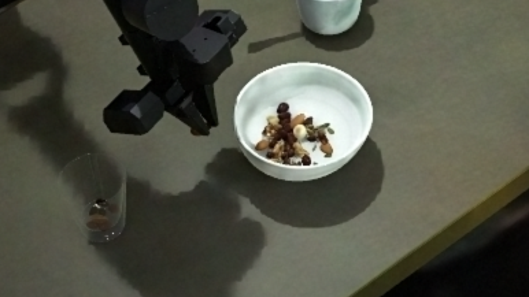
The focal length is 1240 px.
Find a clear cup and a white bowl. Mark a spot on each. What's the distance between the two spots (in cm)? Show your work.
Clear cup: at (107, 178), depth ≈ 140.1 cm
White bowl: at (354, 108), depth ≈ 146.9 cm
Difference across the image ≈ 29.0 cm
Depth difference = 146.9 − 140.1 = 6.8 cm
Straight-line distance = √(difference across the image² + depth difference²) = √(29.0² + 6.8²) = 29.8 cm
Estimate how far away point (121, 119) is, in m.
1.275
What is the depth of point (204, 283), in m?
1.359
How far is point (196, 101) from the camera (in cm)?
137.1
